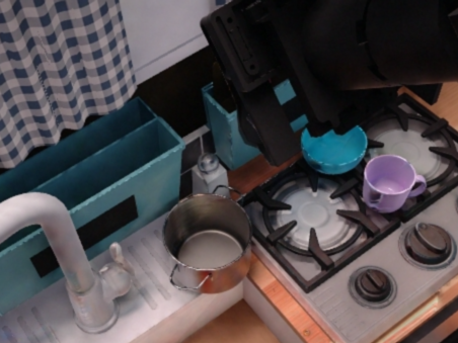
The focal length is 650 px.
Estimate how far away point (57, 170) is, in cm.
67.4
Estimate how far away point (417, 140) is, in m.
0.78
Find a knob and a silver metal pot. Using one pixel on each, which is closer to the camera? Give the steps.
Knob: pixel (373, 283), depth ≈ 66.6 cm
Silver metal pot: pixel (204, 247), depth ≈ 74.3 cm
Comparison: 66.6 < 74.3
Answer: knob
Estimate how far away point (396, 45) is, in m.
0.30
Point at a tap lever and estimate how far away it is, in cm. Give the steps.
Position in the image: (112, 274)
Opposite edges: (103, 278), (128, 262)
Size in pixels = sqrt((128 - 103)^2 + (278 - 262)^2) = 30 px
Real size ≈ 3.1 cm
Depth = focal length * real size / size in pixels = 650 * 3.1 / 30 = 67.2 cm
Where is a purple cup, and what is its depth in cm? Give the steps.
Position in the image: (390, 183)
Opposite edges: (363, 198), (412, 165)
Size in pixels = sqrt((412 - 363)^2 + (198 - 165)^2) = 59 px
Real size ≈ 6.1 cm
Depth = focal length * real size / size in pixels = 650 * 6.1 / 59 = 67.2 cm
